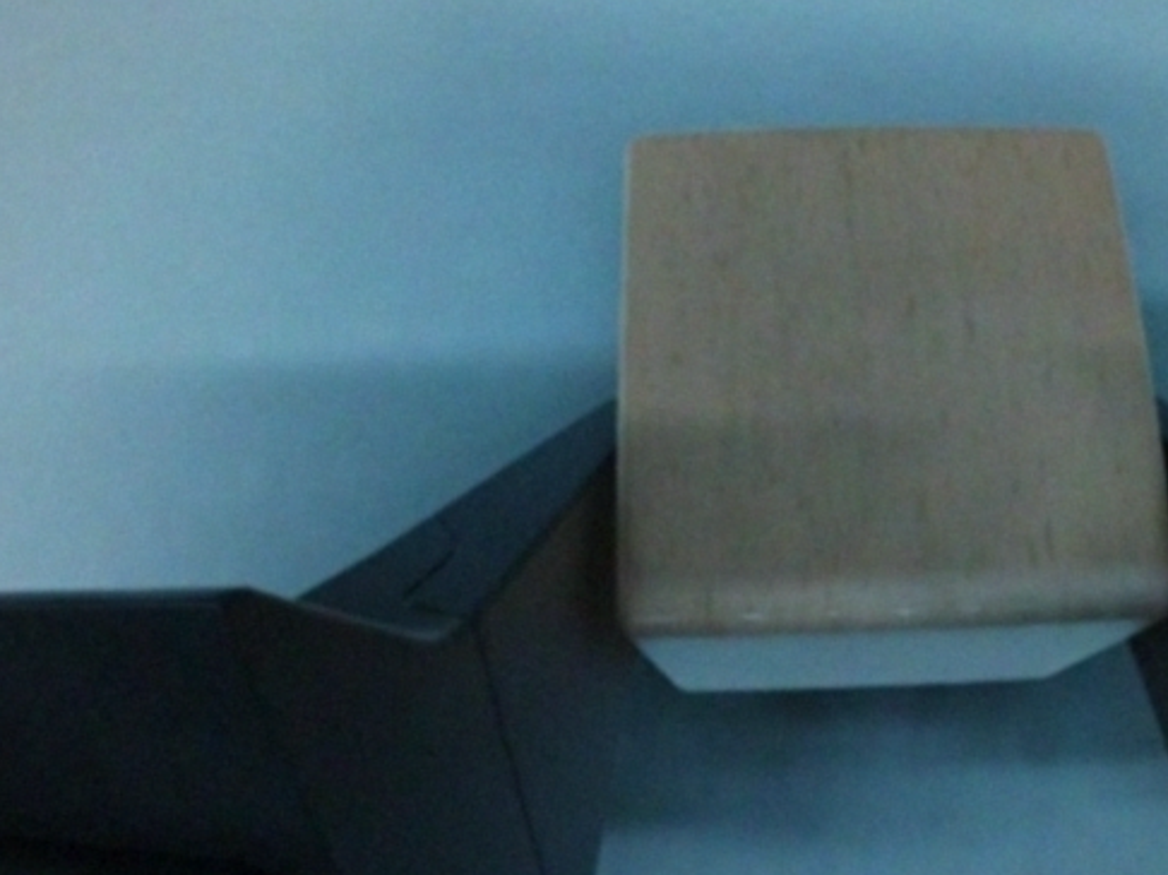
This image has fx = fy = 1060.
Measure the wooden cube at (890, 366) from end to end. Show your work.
True size ~ 5.4 cm
Edges: (883, 125), (900, 684)
Apparent size = sqrt((900 - 883)**2 + (684 - 125)**2) = 559 px
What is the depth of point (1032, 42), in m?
0.155
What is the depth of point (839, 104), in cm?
15.1
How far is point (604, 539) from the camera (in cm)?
8.7
